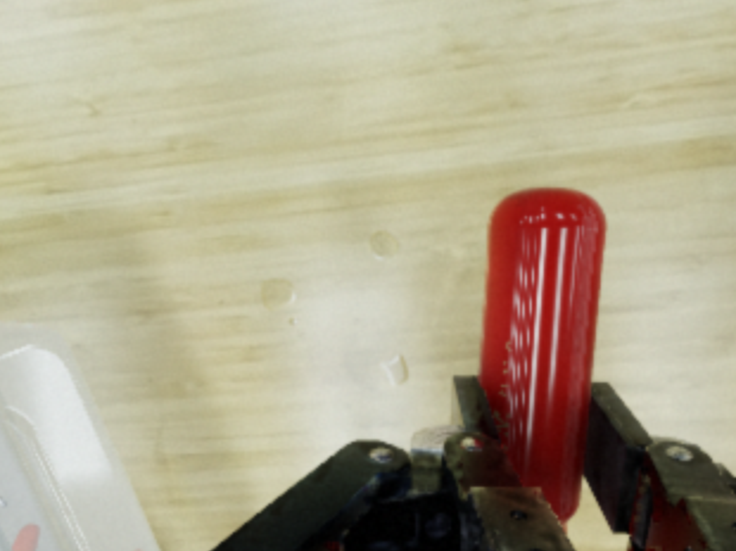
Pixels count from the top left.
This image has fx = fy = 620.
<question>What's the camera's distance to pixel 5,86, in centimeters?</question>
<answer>31.7 centimeters.</answer>
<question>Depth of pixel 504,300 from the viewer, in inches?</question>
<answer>5.7 inches.</answer>
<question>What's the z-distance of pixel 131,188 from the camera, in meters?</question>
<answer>0.311 meters.</answer>
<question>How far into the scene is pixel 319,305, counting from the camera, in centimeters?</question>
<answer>30.3 centimeters.</answer>
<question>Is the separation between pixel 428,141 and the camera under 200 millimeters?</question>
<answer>No.</answer>
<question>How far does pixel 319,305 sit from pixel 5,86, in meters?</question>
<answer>0.189 meters.</answer>
